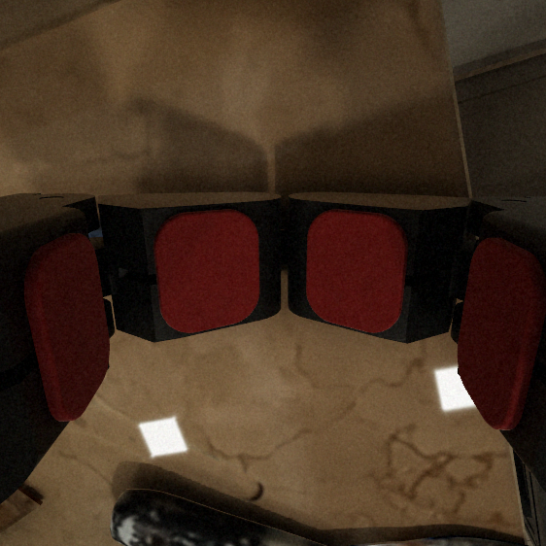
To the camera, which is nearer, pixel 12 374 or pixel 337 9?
pixel 12 374

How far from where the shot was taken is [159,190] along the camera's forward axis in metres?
0.154

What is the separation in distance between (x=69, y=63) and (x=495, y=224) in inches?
5.84

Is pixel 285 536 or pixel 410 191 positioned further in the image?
pixel 285 536

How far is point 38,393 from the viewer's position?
69mm

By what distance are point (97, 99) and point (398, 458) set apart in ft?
0.609

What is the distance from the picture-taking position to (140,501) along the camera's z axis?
180mm

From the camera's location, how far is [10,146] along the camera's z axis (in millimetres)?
158

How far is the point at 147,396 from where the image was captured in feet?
0.594

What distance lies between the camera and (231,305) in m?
0.119

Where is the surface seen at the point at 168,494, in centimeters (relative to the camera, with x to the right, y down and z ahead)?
(-4.8, 10.3, 18.4)

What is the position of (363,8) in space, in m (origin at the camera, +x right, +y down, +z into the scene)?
(0.029, -0.083, 0.127)

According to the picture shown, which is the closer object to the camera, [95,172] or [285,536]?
[95,172]

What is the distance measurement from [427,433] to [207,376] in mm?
97

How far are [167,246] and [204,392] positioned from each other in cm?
9.2

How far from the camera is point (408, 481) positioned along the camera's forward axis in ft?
0.566

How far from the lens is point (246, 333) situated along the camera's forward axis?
0.165 metres
